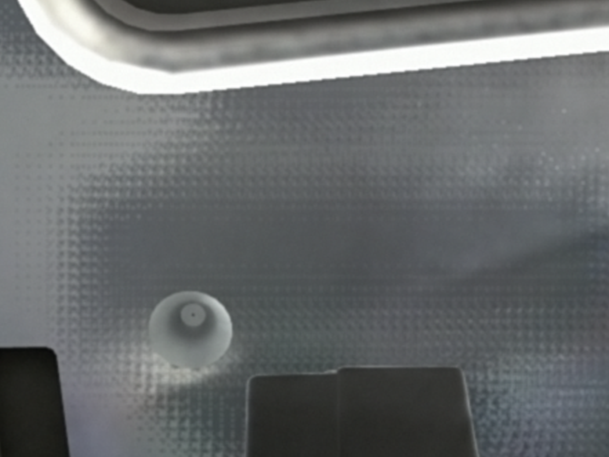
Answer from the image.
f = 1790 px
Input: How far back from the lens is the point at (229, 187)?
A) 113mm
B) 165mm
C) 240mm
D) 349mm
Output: B
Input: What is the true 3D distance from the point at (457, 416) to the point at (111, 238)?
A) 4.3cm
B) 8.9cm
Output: B
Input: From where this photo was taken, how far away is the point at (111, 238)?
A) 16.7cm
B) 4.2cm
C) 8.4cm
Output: A
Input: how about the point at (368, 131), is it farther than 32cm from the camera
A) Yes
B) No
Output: B
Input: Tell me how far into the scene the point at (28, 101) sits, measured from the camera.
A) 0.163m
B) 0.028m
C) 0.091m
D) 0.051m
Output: A
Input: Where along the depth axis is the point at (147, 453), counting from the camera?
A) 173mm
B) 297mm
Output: A
